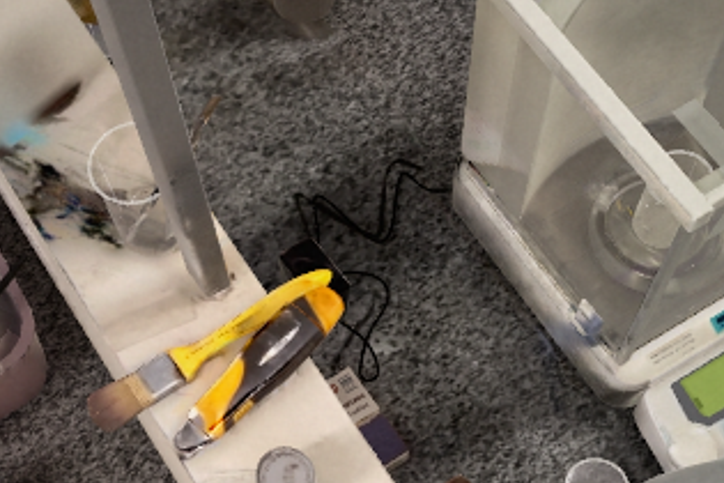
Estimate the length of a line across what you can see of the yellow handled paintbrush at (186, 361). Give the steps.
Actual size ≈ 20.3 cm
Endpoints: (91, 419), (330, 275)
Size in the image = √((330 − 91)² + (419 − 275)²) = 279 px
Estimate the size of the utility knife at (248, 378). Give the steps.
Actual size ≈ 16.0 cm
Endpoints: (177, 450), (335, 292)
Size in the image = √((335 − 177)² + (450 − 292)²) = 223 px
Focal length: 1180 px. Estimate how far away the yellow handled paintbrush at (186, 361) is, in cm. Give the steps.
Distance from the camera = focal length × actual size ÷ size in the image = 1180 × 20.3 ÷ 279 = 85.9 cm
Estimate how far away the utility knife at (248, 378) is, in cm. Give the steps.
Distance from the camera = focal length × actual size ÷ size in the image = 1180 × 16.0 ÷ 223 = 84.7 cm
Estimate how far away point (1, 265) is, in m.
1.043
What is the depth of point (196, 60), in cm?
123.5
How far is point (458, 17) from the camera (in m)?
1.217
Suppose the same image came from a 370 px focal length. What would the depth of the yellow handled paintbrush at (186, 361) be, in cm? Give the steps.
Distance from the camera = focal length × actual size ÷ size in the image = 370 × 20.3 ÷ 279 = 26.9 cm
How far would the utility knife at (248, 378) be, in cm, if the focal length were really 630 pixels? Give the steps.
Distance from the camera = focal length × actual size ÷ size in the image = 630 × 16.0 ÷ 223 = 45.2 cm
